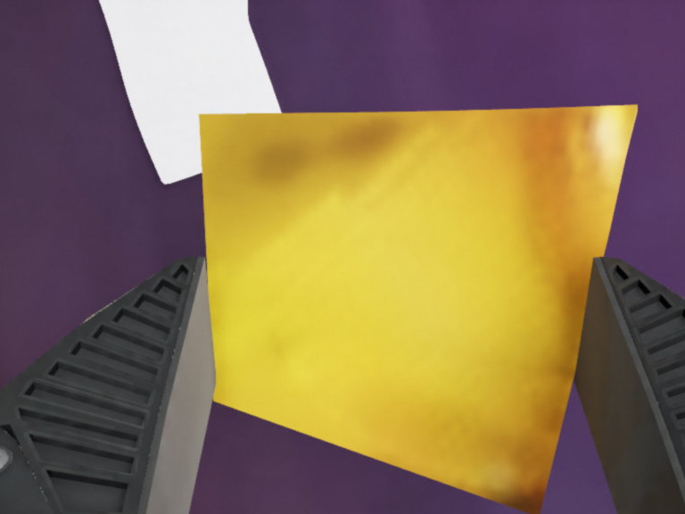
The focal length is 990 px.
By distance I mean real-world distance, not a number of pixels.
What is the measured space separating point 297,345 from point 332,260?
17 millimetres

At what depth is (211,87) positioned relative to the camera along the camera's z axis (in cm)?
28.4

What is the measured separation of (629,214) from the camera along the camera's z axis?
28.6cm

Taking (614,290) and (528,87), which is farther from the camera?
(528,87)

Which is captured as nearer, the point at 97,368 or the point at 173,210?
the point at 97,368

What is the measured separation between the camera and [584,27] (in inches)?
10.98

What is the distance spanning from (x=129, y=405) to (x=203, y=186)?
0.169ft

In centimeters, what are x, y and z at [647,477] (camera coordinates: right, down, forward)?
(4.3, 3.1, 13.8)

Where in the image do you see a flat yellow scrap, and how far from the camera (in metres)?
(424,232), 0.178 metres

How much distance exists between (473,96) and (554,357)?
121 millimetres

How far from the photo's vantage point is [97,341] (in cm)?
14.9

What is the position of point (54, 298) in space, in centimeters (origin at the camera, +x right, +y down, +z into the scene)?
(-8.4, 1.2, 29.2)

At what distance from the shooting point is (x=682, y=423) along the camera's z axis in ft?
0.44

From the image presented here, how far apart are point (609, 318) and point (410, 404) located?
1.70 inches

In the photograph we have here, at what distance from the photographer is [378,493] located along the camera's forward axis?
299 millimetres

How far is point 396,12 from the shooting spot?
282 mm

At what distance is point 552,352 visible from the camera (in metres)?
0.18

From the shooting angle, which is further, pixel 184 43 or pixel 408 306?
pixel 184 43
